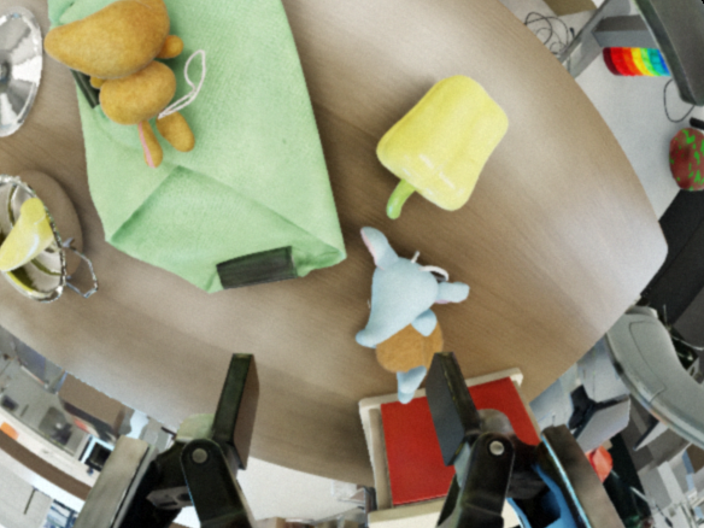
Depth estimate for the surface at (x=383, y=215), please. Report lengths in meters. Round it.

0.18 meters.

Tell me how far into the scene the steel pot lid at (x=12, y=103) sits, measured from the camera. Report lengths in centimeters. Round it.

11 centimeters.

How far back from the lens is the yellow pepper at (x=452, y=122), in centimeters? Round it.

12 centimeters.

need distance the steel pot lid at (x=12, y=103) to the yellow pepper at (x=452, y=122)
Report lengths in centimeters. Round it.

27 centimeters.

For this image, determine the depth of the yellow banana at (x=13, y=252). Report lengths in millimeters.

137 millimeters.

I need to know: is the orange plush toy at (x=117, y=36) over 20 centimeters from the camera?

No.

